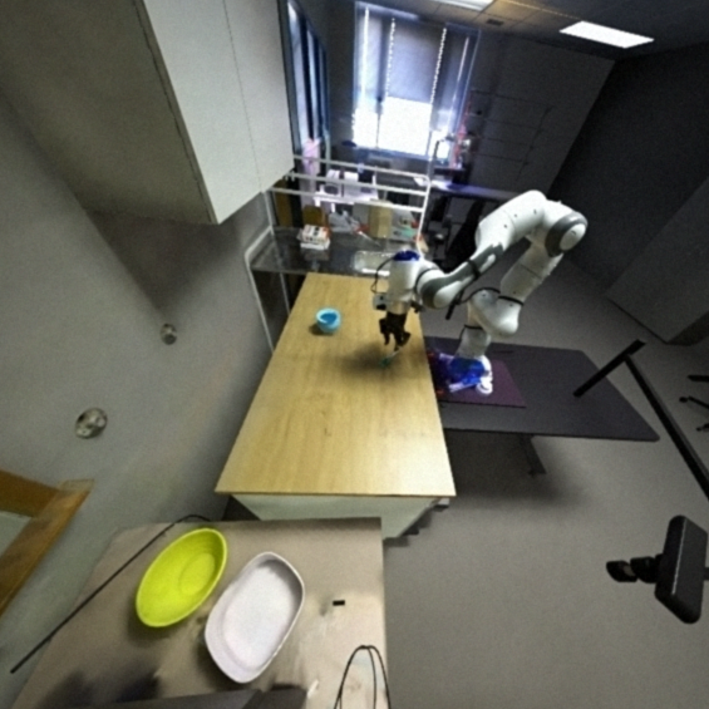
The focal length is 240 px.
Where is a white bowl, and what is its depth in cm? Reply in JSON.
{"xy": [267, 581], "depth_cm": 63.8}
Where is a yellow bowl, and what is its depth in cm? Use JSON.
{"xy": [186, 571], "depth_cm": 63.5}
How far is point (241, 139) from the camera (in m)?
0.713
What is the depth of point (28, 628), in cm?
51.6
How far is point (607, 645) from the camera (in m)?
1.147
